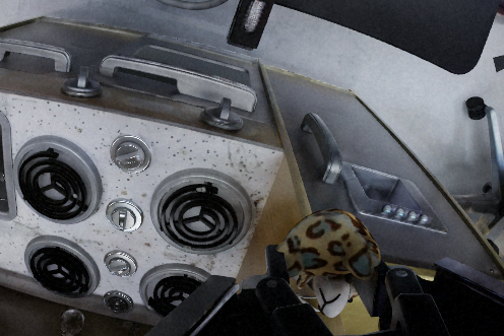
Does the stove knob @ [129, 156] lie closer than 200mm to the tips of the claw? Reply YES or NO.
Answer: NO
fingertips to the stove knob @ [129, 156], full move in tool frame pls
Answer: left by 168mm, then up by 15mm, then forward by 240mm
